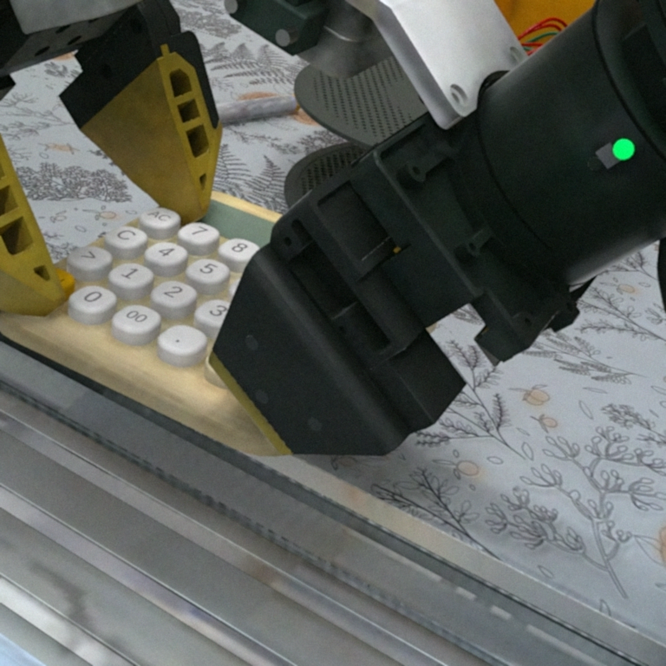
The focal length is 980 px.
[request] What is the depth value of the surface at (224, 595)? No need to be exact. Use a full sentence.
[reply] The picture puts the surface at (224, 595) at a depth of 0.33 metres.
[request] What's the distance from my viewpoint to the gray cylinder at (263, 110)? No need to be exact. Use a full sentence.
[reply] From where the picture was taken, the gray cylinder at (263, 110) is about 0.70 metres away.
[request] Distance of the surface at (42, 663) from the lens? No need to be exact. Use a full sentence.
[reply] The picture puts the surface at (42, 663) at a depth of 0.30 metres.
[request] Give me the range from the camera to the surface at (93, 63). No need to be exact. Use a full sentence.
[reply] Looking through the camera, the surface at (93, 63) is about 0.38 metres away.
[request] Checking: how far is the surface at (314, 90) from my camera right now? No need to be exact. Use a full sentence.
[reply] The surface at (314, 90) has a depth from the camera of 0.56 metres.
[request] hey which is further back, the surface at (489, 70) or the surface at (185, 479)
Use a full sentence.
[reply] Given the surface at (489, 70) and the surface at (185, 479), the farther one from the lens is the surface at (185, 479).
